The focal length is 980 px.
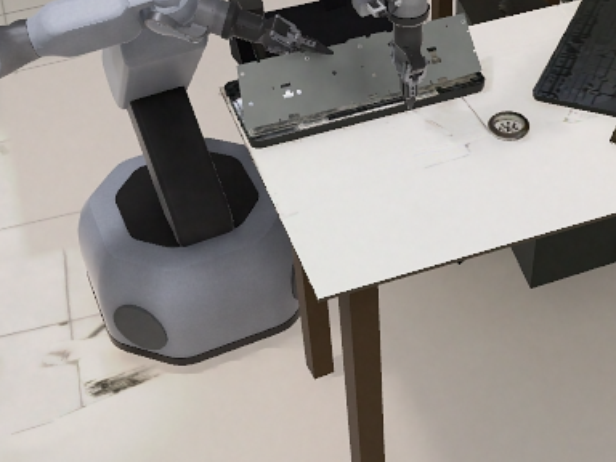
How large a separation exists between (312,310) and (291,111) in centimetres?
53.3

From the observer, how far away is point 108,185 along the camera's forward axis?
2.364 m

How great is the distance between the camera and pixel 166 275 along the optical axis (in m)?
2.145

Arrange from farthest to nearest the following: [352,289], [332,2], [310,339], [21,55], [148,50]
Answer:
[332,2] > [310,339] > [148,50] > [21,55] > [352,289]

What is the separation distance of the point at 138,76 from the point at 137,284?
47.0 centimetres

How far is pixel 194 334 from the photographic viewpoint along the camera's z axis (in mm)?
2213

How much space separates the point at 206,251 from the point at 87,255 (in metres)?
0.321

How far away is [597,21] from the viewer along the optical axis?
1.925m

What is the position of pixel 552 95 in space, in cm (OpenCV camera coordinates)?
(44.1, -24.4, 175.9)

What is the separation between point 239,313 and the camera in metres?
2.228

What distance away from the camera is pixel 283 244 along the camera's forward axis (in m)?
2.230

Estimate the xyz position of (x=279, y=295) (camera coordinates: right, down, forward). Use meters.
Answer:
(-0.064, 0.149, 2.248)

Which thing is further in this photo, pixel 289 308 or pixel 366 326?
pixel 289 308

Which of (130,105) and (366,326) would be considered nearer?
(366,326)

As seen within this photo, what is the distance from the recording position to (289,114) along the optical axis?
5.649 ft

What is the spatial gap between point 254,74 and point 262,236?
1.811 ft

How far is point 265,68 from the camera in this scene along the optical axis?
5.683 ft
